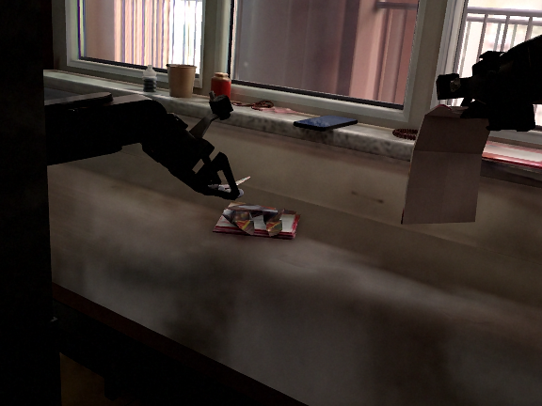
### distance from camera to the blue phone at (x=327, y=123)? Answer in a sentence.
The distance between the lens and the blue phone at (x=327, y=123) is 116.9 cm.

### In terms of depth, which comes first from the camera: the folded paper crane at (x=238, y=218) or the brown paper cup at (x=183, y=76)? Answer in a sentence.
Of the folded paper crane at (x=238, y=218) and the brown paper cup at (x=183, y=76), the shallower in depth is the folded paper crane.

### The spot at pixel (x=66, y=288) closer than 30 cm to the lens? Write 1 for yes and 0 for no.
0

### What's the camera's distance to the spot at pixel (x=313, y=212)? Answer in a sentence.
The distance from the camera to the spot at pixel (x=313, y=212) is 117.7 cm.

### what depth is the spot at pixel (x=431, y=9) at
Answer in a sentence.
Looking through the camera, the spot at pixel (x=431, y=9) is about 113.0 cm away.

